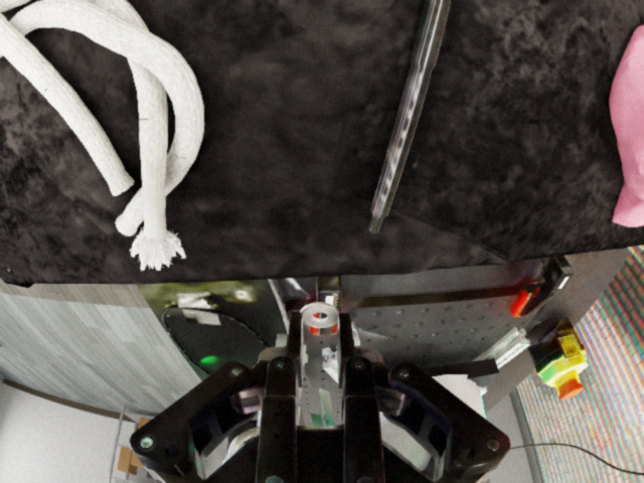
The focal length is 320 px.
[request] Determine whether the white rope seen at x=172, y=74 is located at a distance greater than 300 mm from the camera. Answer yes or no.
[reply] No
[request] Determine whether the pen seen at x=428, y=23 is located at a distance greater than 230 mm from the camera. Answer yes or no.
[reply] No
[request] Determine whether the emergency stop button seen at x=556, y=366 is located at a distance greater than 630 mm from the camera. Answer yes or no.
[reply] No
